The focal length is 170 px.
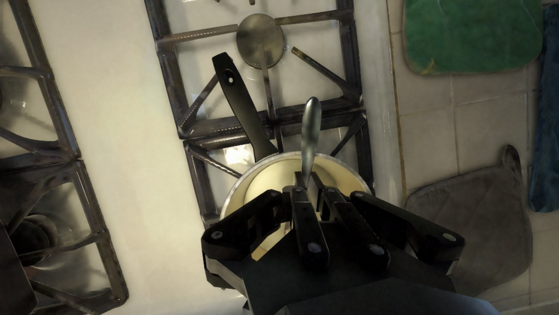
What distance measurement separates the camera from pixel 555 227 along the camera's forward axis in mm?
278

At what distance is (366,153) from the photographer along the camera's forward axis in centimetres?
25.2

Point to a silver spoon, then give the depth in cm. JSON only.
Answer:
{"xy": [315, 105], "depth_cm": 12.9}

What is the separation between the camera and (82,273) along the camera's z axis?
11.28 inches

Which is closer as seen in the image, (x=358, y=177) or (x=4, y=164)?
(x=358, y=177)

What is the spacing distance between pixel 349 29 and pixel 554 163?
1.198 feet

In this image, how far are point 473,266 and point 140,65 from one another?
1.861ft

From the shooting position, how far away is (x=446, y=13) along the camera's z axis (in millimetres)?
229

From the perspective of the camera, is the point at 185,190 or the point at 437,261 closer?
the point at 437,261

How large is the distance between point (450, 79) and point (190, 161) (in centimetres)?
38.3

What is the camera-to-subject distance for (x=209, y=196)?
0.253 metres

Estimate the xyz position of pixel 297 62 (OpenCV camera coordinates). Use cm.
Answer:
(2.7, -14.6, 26.4)

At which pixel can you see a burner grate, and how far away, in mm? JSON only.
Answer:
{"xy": [162, 25], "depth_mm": 219}

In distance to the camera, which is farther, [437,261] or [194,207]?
[194,207]

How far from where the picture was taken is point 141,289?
26.8cm

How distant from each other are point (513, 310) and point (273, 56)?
56.8 cm

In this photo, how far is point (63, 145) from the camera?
0.745ft

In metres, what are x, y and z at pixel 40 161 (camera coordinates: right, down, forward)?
(-0.317, 0.005, 0.229)

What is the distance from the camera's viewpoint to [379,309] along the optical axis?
3.7 cm
